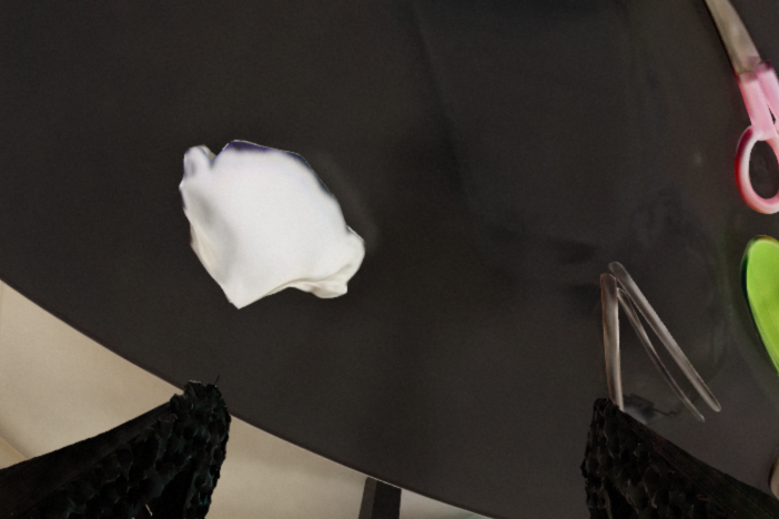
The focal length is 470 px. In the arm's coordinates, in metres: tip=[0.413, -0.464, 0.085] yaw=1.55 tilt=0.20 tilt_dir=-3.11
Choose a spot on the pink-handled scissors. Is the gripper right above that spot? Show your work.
Pink-handled scissors: at (736, 48)
Spot straight below the gripper: (414, 317)
Error right in the image ≈ 0.119 m
Error up in the image ≈ 0.111 m
Image right, in the arm's axes = (cos(yaw), sin(yaw)) = (cos(1.55), sin(1.55)) = (0.021, 1.000)
Image up, in the arm's axes = (-sin(yaw), cos(yaw)) = (-1.000, 0.021)
Move = error right × image right + error up × image up = 0.119 × (0.021, 1.000) + 0.111 × (-1.000, 0.021) = (-0.109, 0.121) m
Goal = tip + move = (0.413, -0.464) + (-0.109, 0.121) = (0.304, -0.343) m
Distance to move = √((-0.109)² + 0.121²) = 0.163 m
Lined up (within 0.02 m)? 0.163 ≥ 0.02, so no
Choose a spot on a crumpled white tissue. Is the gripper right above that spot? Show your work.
Crumpled white tissue: at (286, 213)
Spot straight below the gripper: (414, 317)
Error right in the image ≈ -0.038 m
Error up in the image ≈ 0.040 m
Image right, in the arm's axes = (cos(yaw), sin(yaw)) = (cos(1.55), sin(1.55)) = (0.021, 1.000)
Image up, in the arm's axes = (-sin(yaw), cos(yaw)) = (-1.000, 0.021)
Move = error right × image right + error up × image up = -0.038 × (0.021, 1.000) + 0.040 × (-1.000, 0.021) = (-0.041, -0.037) m
Goal = tip + move = (0.413, -0.464) + (-0.041, -0.037) = (0.372, -0.501) m
Distance to move = √((-0.041)² + (-0.037)²) = 0.055 m
Lined up (within 0.02 m)? 0.055 ≥ 0.02, so no
